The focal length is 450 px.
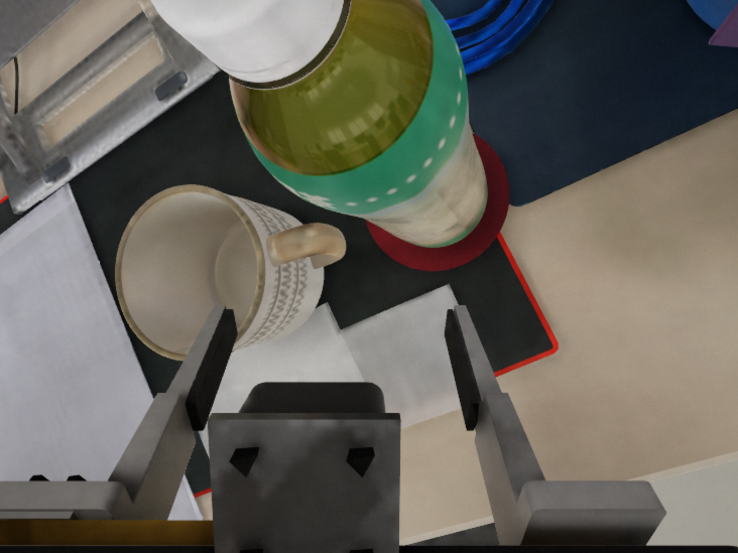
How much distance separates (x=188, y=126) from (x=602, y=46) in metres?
0.27

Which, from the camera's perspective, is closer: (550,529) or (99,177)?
(550,529)

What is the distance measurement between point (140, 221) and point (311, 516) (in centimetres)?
20.9

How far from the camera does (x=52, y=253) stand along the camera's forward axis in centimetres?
35.2

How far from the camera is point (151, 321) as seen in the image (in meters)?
0.24

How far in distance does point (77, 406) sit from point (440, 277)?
294mm

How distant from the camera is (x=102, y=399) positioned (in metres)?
0.34

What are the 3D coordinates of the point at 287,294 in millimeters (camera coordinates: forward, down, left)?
(236, 9, 43)

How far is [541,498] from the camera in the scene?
0.09 meters

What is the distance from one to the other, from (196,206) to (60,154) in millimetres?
180

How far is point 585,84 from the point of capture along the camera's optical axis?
0.25 meters

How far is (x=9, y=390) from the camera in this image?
365 mm

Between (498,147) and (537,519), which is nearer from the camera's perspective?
(537,519)

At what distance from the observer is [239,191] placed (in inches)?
12.09

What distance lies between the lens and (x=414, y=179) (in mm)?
115

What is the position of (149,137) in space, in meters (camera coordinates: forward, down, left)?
(0.329, -0.102, 0.161)
